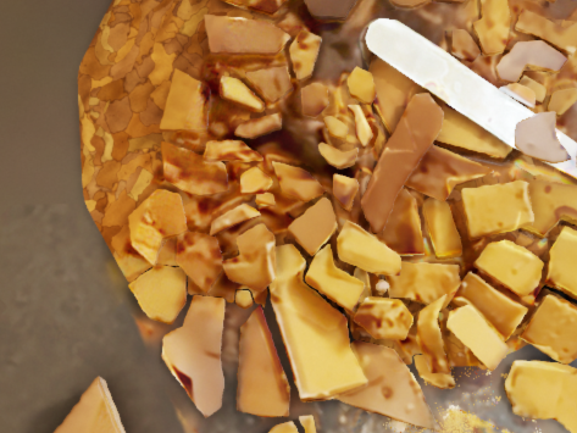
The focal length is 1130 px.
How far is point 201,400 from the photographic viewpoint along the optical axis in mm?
875

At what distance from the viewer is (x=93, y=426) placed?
2.708 ft

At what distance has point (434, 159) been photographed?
34.29 inches

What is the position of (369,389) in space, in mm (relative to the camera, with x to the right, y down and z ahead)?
(62, 134, 874)

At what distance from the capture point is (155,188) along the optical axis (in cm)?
90.5

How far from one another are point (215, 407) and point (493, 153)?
29.6cm

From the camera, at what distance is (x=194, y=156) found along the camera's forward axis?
89.8 cm

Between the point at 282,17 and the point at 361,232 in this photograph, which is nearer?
the point at 361,232

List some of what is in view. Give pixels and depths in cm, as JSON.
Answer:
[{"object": "small golden-brown block", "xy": [511, 273], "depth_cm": 86.7}, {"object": "flat brown bar", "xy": [423, 133], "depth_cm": 86.8}, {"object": "golden-yellow chunk", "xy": [373, 310], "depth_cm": 87.1}]

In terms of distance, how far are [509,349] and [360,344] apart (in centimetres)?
11.7

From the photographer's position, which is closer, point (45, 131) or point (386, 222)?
point (386, 222)

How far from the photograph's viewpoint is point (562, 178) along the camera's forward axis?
893 millimetres

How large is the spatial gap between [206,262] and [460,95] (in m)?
0.239

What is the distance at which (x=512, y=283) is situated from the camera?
34.14 inches

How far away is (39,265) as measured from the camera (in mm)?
907

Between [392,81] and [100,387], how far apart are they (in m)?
0.328

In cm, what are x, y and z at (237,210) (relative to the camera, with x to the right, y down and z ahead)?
(-4.0, -0.5, 88.6)
